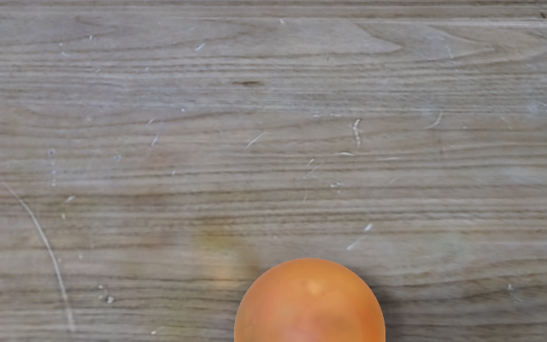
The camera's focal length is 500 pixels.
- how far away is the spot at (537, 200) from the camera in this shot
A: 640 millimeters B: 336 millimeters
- B
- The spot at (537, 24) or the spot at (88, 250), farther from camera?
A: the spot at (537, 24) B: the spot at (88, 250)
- A
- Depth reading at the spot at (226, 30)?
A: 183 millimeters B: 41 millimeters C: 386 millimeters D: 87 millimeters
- C
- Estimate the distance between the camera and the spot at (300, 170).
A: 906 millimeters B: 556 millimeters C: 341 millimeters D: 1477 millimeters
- C
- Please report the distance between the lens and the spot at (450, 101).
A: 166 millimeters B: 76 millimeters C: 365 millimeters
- C
